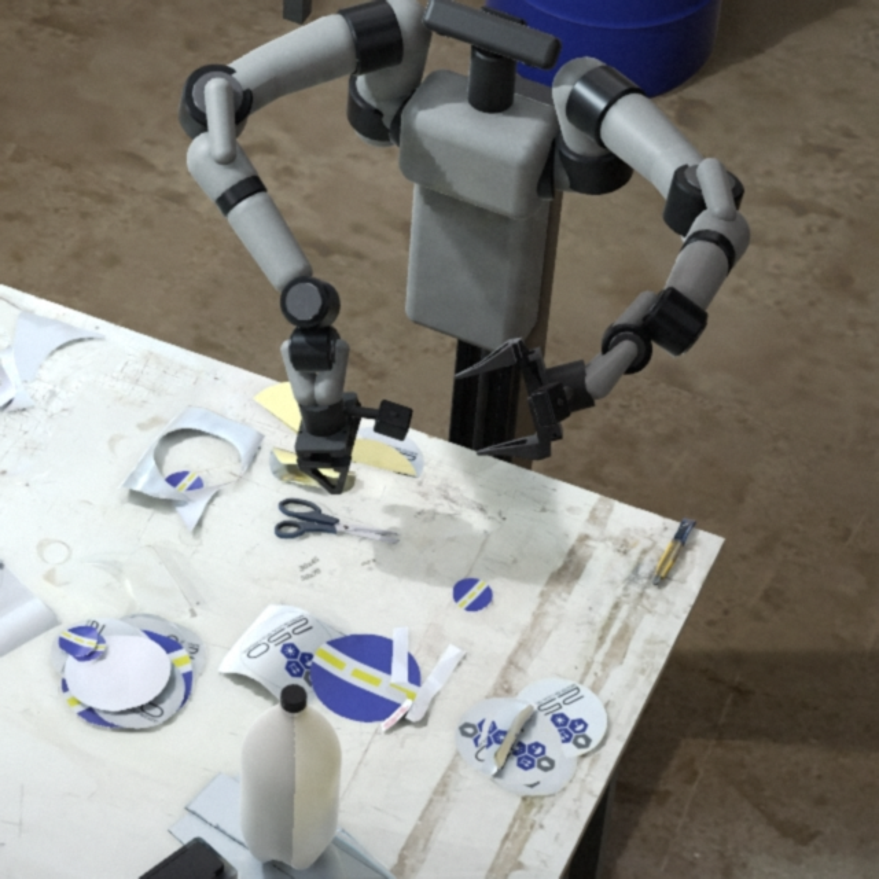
> What's the length of the vector from the white paper offcut at (249, 445) to the white plastic bottle at (294, 835)?
A: 4 feet
B: 2 feet
B
> Does the white plastic bottle at (294, 835) measure less than 0.8 feet from side to side?
A: No
B: Yes
B
> distance from camera to the short white paper strip at (403, 677)?
A: 14 feet
B: 22 feet
A
